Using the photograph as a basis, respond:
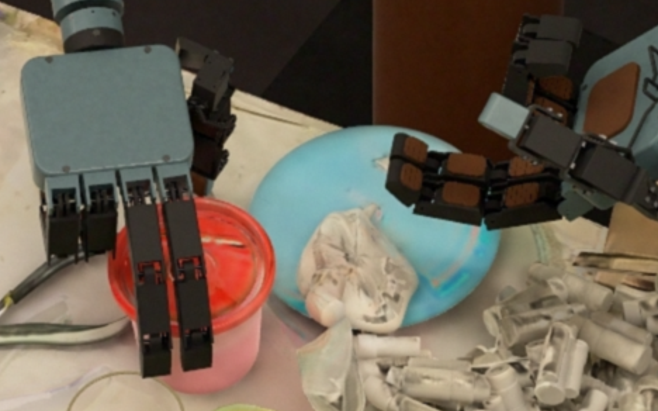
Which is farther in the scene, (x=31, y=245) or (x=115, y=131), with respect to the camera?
(x=31, y=245)

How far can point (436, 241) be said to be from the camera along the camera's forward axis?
7.814 feet

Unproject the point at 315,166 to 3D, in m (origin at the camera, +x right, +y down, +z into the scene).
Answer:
(-0.010, -0.028, 2.427)

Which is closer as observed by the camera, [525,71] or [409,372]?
[525,71]

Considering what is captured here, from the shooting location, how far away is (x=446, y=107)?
107.07 inches

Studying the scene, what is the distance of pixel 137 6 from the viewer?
11.524 feet

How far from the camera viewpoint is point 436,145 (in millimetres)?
2435

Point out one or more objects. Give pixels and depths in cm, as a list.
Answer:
- cardboard strip (633, 263): 239.5 cm

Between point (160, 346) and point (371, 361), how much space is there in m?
0.181

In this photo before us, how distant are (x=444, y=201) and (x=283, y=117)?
0.351m

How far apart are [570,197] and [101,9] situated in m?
0.352

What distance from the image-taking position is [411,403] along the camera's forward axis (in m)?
2.258

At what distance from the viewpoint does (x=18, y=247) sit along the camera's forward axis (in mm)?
2418

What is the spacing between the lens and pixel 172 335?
2.258m

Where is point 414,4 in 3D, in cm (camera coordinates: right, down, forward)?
(6.8, -15.9, 263.4)

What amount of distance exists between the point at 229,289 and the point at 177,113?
0.137 metres

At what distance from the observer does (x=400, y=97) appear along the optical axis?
9.004 ft

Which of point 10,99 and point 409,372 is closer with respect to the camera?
point 409,372
